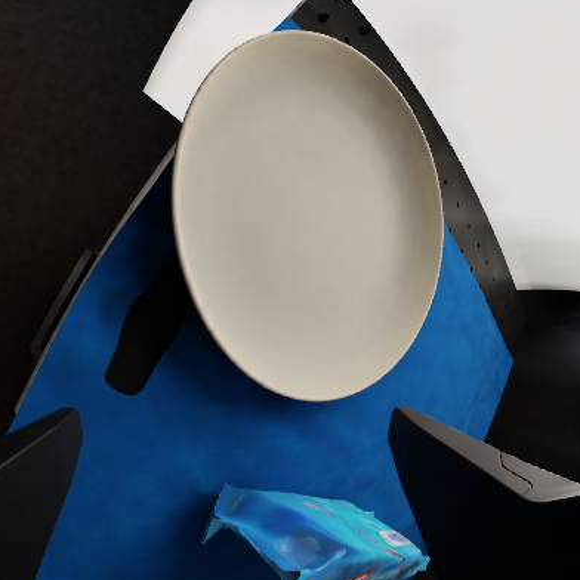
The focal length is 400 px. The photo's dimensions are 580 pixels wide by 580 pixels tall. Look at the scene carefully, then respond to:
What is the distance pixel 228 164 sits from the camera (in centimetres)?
18.7

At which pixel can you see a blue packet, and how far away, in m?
[352,561], 0.164 m

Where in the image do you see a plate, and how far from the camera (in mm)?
(304, 216), 220 mm

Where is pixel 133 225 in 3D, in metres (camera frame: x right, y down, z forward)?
(-0.066, -0.029, 0.161)

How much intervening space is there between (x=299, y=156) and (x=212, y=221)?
68 mm

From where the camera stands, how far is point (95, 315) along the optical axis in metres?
0.152

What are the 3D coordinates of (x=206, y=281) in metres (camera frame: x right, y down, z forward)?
(-0.038, -0.004, 0.178)

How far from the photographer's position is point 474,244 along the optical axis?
14.73 inches

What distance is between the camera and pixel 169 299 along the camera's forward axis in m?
0.177

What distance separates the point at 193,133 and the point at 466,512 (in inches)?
6.51

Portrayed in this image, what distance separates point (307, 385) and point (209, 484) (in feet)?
0.250

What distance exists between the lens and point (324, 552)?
0.159 metres

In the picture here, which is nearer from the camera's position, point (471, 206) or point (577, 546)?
point (577, 546)

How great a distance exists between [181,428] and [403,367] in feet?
0.606

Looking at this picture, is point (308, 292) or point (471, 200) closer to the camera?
point (308, 292)

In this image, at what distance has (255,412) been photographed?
0.693 ft

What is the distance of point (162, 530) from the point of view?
0.584ft

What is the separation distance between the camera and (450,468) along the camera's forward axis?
75mm

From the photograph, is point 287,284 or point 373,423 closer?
point 287,284
